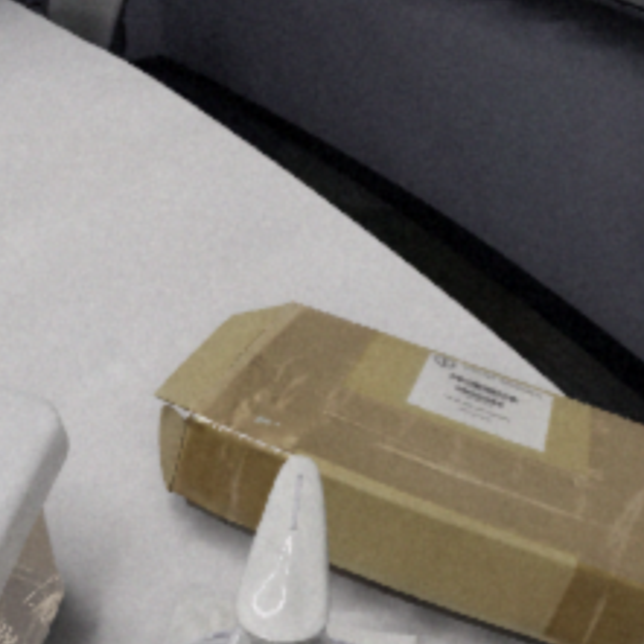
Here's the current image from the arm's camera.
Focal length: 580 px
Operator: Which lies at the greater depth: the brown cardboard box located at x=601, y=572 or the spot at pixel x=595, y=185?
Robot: The spot at pixel x=595, y=185
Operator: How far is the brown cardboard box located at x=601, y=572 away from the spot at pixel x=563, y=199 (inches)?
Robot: 53.5in
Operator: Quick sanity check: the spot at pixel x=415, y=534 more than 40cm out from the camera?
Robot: No
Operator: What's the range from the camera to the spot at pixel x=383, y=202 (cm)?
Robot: 201.0cm
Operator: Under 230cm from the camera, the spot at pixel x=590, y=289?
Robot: Yes
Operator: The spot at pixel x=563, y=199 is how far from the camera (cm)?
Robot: 140.6cm
